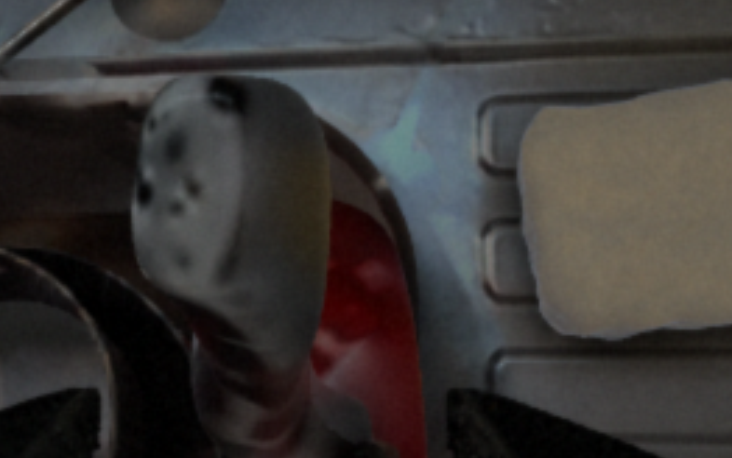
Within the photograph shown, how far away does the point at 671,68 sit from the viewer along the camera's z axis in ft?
1.09

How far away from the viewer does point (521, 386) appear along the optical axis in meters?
0.31

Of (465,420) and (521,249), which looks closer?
(465,420)

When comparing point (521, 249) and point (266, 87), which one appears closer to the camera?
point (266, 87)

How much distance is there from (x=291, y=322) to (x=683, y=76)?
10.30 inches

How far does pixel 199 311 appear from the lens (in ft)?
0.31

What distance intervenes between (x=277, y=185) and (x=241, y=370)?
0.03m

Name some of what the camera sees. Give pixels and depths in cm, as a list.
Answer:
- frying pan (252, 180): 8.9 cm

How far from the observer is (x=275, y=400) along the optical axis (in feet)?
0.43

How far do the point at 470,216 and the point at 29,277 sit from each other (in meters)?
0.18

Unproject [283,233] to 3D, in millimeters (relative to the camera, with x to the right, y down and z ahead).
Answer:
(-9, 0, 98)

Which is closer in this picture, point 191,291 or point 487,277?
point 191,291

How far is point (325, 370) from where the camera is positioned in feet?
0.87

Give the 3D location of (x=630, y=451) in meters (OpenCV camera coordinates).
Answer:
(0.037, 0.031, 0.136)

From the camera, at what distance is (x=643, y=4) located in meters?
0.34

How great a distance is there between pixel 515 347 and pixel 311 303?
0.702 ft

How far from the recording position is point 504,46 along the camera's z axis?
336mm

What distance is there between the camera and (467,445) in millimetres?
151
